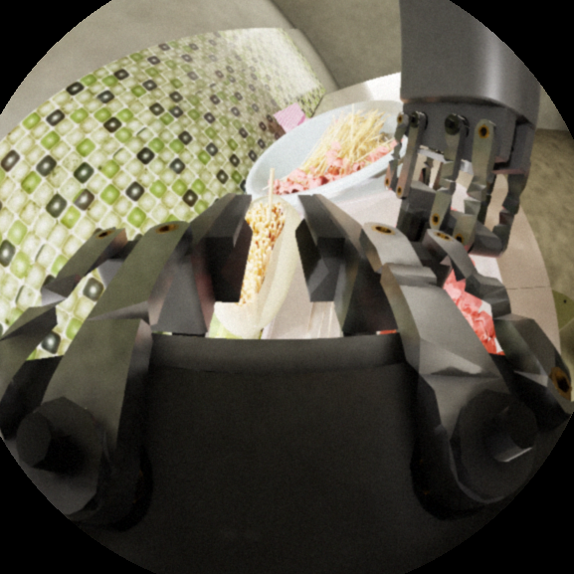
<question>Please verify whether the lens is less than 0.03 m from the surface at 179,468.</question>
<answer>yes</answer>
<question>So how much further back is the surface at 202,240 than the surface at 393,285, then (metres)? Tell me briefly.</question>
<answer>By about 0.021 m.</answer>
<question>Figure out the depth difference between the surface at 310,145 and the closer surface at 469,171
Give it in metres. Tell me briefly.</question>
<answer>Depth difference is 0.393 m.</answer>
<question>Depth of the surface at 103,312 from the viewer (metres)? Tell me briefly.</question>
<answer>0.021 m or so.</answer>
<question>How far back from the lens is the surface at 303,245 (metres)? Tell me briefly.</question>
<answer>About 0.090 m.</answer>
